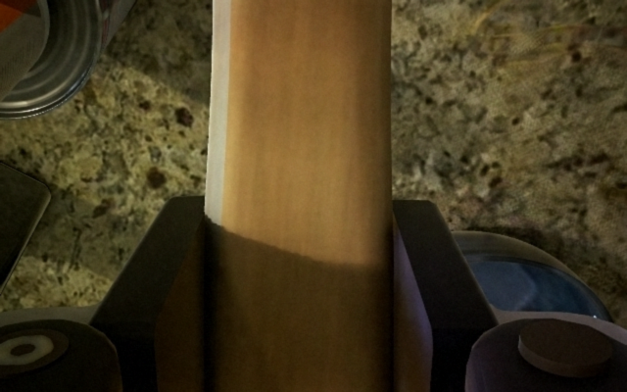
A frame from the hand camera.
the point at (x=307, y=388) camera range - 3.1 inches
camera range gap the point at (x=458, y=54) over the point at (x=229, y=248) - 11.1 inches
distance from camera to the point at (x=571, y=123) - 15.1 inches
depth reading for the point at (x=299, y=199) - 3.0 inches
